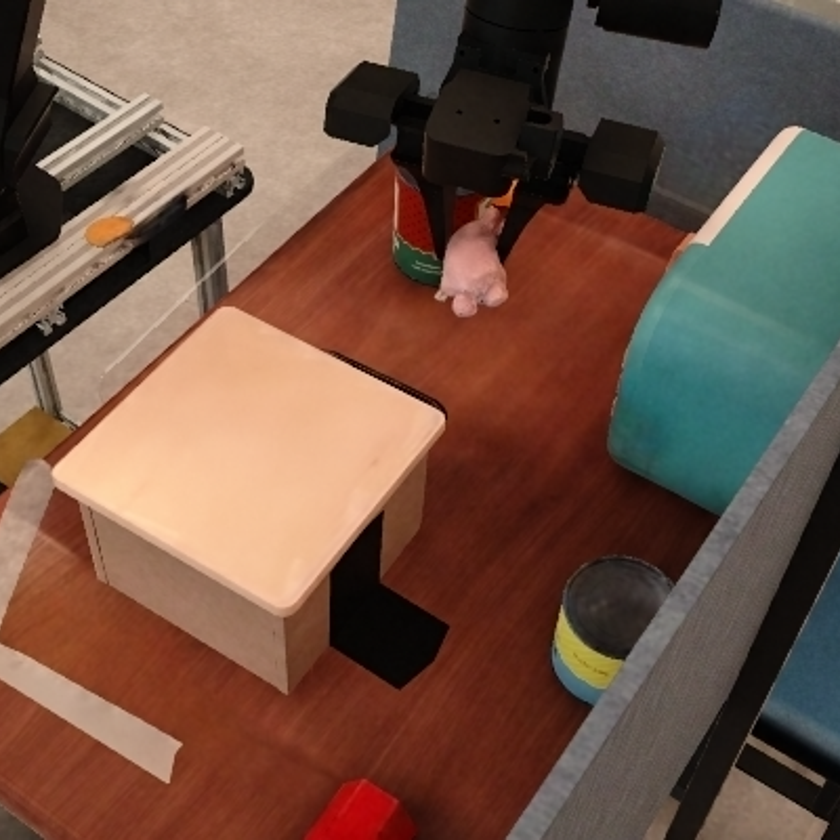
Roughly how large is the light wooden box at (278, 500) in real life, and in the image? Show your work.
Actual span ≈ 17.8 cm
Opposite edges: (120, 403), (388, 568)
Apparent span = sqrt((388 - 120)^2 + (568 - 403)^2) = 315 px
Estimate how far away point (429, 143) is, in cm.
68.4
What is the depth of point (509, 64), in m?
0.705
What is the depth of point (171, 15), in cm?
231.1
